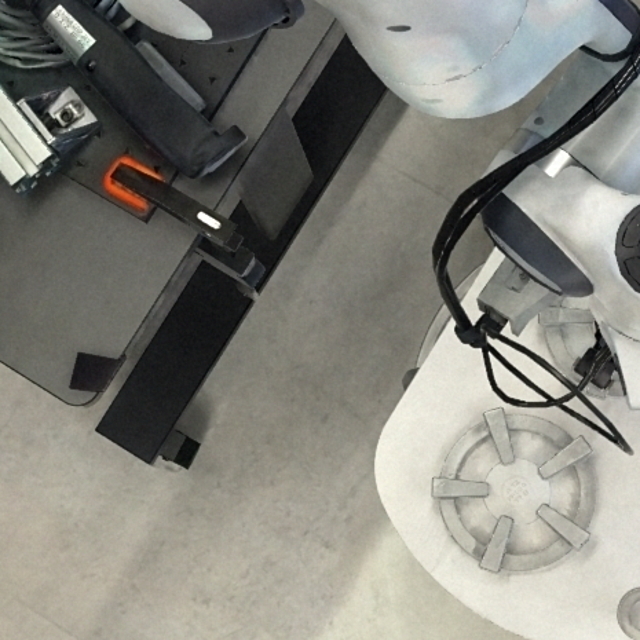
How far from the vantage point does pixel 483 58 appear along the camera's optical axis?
1222 mm

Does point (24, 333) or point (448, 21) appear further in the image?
point (24, 333)

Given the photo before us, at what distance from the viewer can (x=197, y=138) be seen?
1.503 meters

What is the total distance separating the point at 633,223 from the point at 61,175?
1.392 feet

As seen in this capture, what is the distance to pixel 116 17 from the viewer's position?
155.0cm

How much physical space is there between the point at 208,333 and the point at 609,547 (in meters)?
0.576

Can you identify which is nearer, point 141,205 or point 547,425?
point 141,205

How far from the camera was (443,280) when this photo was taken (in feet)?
4.908

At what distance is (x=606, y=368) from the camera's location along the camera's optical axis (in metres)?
1.629

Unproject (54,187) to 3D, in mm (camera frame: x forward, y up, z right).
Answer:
(1544, 96, -193)

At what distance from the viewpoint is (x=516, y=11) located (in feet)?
4.010

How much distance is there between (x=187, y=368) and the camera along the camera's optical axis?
2192 millimetres

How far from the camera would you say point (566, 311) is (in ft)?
5.863

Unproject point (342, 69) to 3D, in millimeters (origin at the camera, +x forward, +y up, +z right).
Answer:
(2233, 262, 23)

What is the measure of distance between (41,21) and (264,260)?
72.1 centimetres

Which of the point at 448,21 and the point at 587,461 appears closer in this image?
the point at 448,21

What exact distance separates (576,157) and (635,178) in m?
0.046
